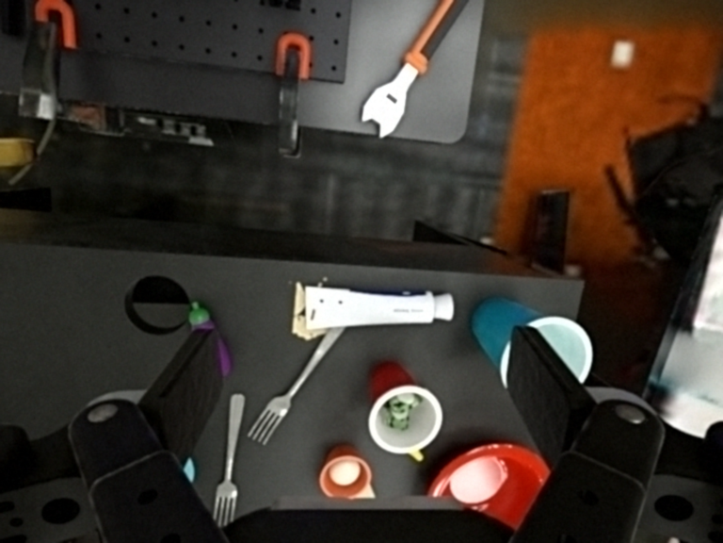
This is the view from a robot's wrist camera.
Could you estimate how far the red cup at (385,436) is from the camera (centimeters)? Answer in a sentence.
Its depth is about 47.4cm.
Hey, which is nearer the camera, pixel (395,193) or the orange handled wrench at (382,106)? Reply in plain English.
The orange handled wrench at (382,106), by the look of it.
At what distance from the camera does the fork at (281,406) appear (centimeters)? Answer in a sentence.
The fork at (281,406) sits about 54.2cm away.
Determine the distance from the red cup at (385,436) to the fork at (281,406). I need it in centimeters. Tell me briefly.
Somewhere around 14.4cm.
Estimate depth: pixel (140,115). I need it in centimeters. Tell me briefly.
110.2cm from the camera.
